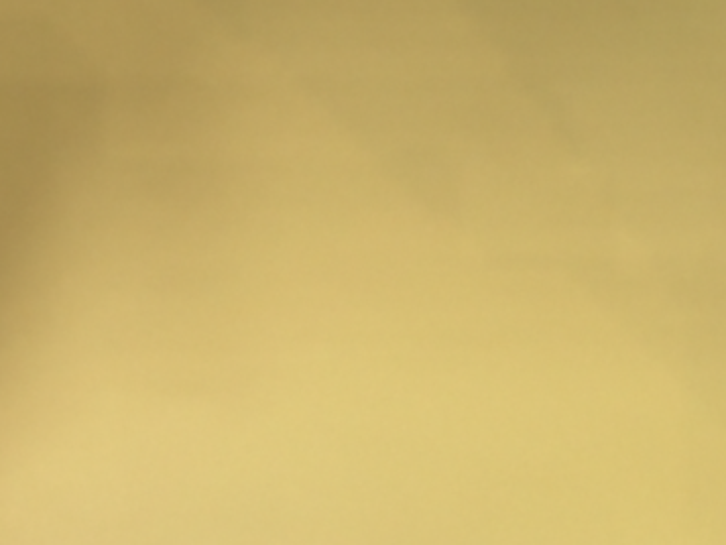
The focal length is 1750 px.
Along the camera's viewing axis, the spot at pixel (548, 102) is 6.2cm out.
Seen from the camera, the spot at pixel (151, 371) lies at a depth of 6.7cm.
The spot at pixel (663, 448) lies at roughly 6.8cm from the camera.
